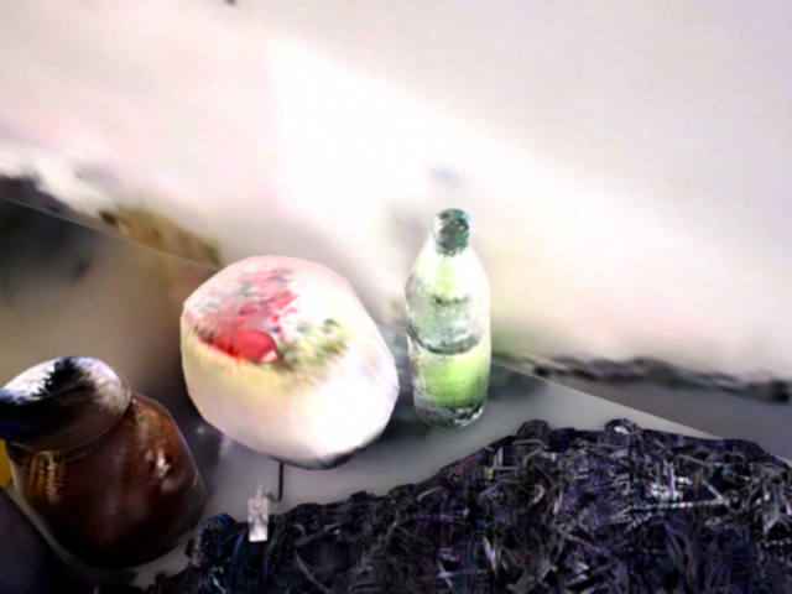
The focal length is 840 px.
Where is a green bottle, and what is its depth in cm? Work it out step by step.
Pixel: (452, 314)
Edge pixels: (407, 329), (489, 327)
Apparent size = sqrt((489 - 407)^2 + (329 - 327)^2) = 82 px
Actual size: about 6.6 cm
Depth = focal length * actual size / apparent size = 840 * 6.6 / 82 = 67.6 cm
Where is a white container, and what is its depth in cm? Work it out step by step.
Pixel: (288, 358)
Edge pixels: (223, 269), (349, 461)
Apparent size = sqrt((349 - 223)^2 + (461 - 269)^2) = 230 px
Actual size: about 18.4 cm
Depth = focal length * actual size / apparent size = 840 * 18.4 / 230 = 67.2 cm
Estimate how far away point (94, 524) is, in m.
0.615
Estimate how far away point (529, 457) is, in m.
0.666
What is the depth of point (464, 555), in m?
0.574
